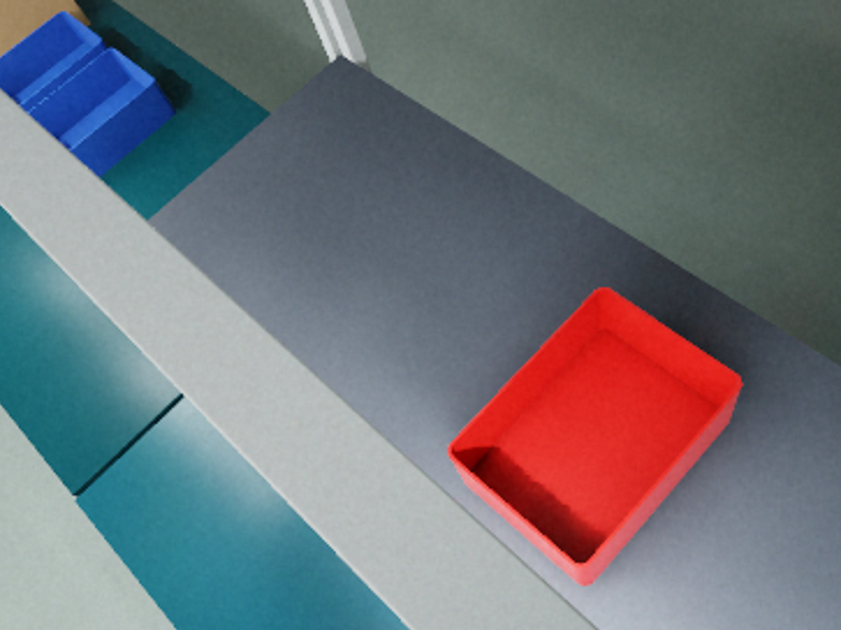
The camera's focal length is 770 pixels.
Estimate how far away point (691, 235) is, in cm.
249.4
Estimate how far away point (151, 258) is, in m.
0.654
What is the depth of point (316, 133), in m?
1.349
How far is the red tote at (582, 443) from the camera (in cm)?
96.2
